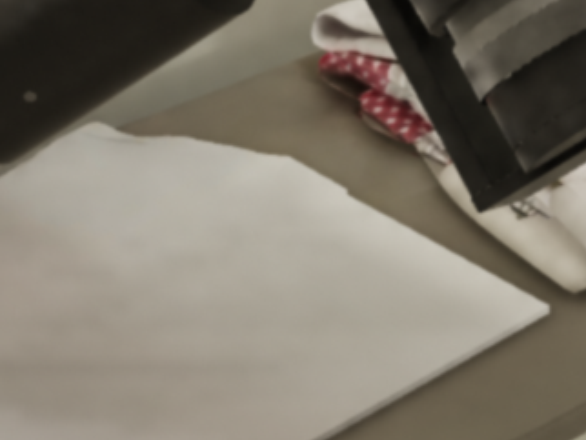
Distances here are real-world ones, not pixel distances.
| d(the spot at (517,150), the spot at (126,308)) | 0.79 m |
| camera proximity the spot at (161,13) vs the spot at (126,308) | the spot at (161,13) |
| camera-to-spot at (517,150) distance | 1.51 m |
| camera-to-spot at (30,319) distance | 2.27 m |
| Euclidean distance the spot at (30,319) to the spot at (408,304) | 0.21 m |
| the spot at (408,304) distance from viewpoint | 2.27 m |
